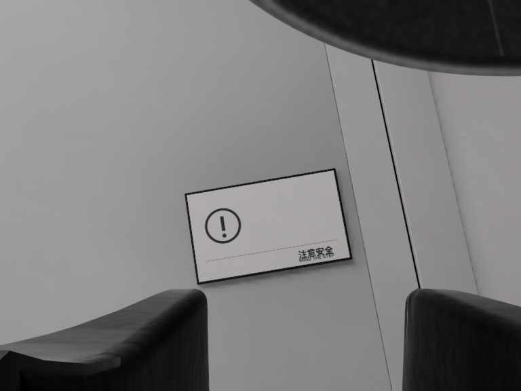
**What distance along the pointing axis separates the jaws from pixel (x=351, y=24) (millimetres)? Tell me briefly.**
55 mm more.

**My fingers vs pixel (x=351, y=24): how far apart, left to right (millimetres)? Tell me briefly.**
Something like 14 mm to the right.

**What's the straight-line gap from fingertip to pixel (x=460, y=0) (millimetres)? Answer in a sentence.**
Distance is 112 mm.

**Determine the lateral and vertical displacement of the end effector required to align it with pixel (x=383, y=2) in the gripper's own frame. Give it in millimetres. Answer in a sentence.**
Translate 24 mm to the right and 65 mm up.

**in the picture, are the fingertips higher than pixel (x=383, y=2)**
No.

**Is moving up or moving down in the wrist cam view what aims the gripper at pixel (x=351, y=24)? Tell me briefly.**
Should be up.

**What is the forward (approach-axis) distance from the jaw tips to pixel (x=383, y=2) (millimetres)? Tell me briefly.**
Estimated 66 mm.

